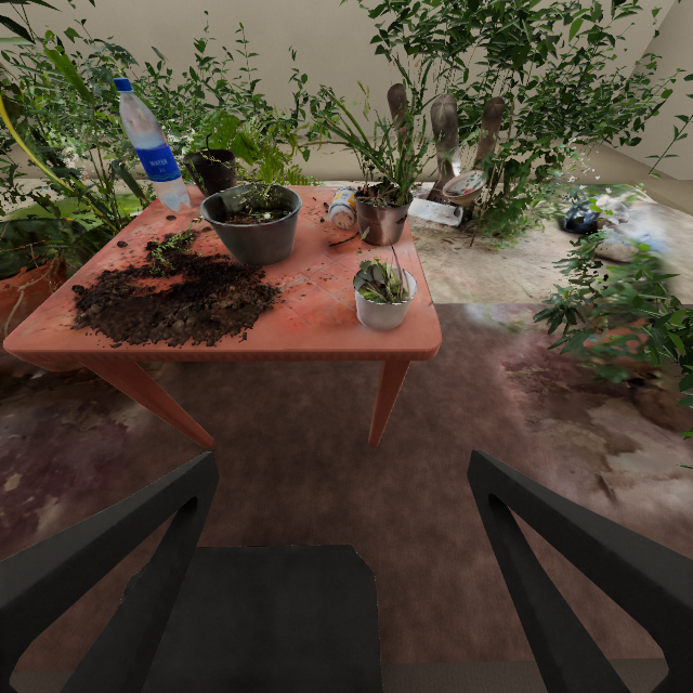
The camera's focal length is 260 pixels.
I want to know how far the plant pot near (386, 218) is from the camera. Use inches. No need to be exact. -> Approx. 25 in
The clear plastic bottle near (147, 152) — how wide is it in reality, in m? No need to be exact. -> Approx. 0.08 m
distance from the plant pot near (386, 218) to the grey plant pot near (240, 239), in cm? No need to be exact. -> Approx. 34 cm
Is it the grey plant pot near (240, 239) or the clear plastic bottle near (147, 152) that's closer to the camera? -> The grey plant pot
